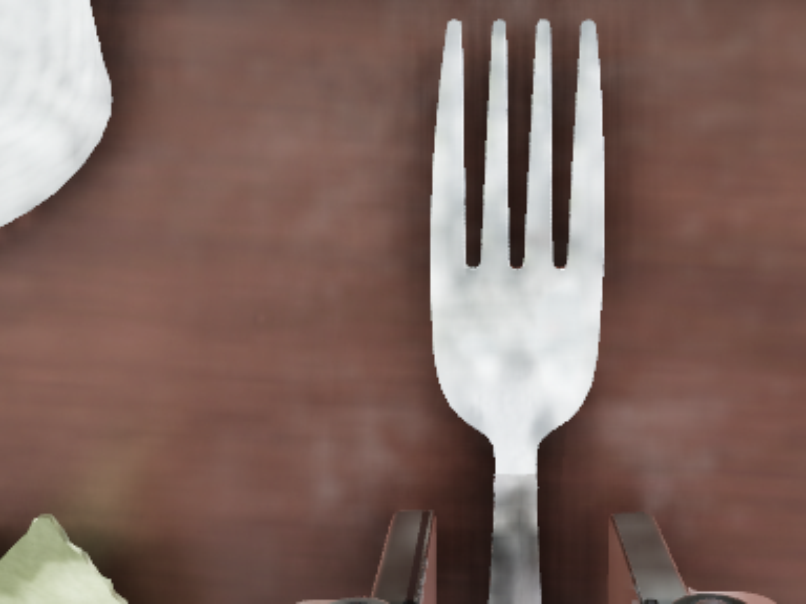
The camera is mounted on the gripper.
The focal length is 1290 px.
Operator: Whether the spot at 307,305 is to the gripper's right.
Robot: no
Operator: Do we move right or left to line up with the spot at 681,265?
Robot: right
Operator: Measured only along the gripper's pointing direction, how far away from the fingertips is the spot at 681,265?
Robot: around 0.7 cm
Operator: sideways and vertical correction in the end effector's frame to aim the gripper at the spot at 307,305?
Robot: left by 3.4 cm and up by 4.1 cm
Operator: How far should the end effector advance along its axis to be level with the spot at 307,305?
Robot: around 0.7 cm
